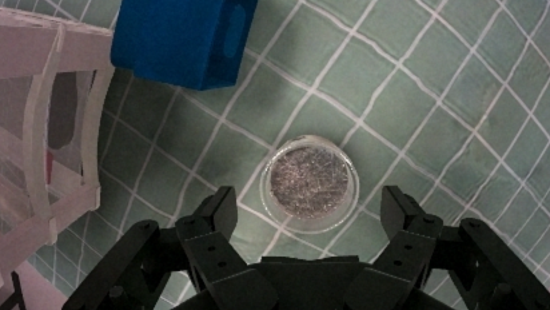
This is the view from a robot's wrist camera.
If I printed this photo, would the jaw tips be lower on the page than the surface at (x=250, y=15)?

yes

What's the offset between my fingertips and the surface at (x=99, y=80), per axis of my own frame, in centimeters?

15.0 cm to the left / 7.3 cm up / 3.1 cm forward

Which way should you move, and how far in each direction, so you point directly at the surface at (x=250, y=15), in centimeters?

3.7 cm to the left / 10.7 cm up

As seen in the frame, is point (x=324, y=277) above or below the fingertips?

below

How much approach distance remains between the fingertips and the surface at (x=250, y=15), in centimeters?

4.4 cm

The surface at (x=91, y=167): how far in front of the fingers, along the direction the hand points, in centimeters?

3.2 cm

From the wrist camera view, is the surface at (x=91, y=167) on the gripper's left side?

yes

